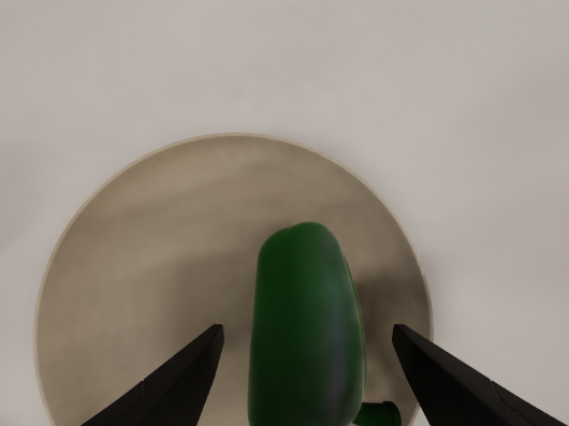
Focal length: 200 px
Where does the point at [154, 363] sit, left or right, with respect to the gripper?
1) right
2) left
2) left
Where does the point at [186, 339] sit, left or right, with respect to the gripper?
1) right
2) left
2) left
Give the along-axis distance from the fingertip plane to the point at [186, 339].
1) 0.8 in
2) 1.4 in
2) 1.4 in
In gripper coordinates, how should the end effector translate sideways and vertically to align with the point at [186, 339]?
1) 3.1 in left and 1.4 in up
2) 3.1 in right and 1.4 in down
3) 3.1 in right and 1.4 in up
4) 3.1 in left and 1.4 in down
4) 3.1 in left and 1.4 in down
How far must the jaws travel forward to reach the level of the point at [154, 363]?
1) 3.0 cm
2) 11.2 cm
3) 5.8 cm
1) 3.0 cm
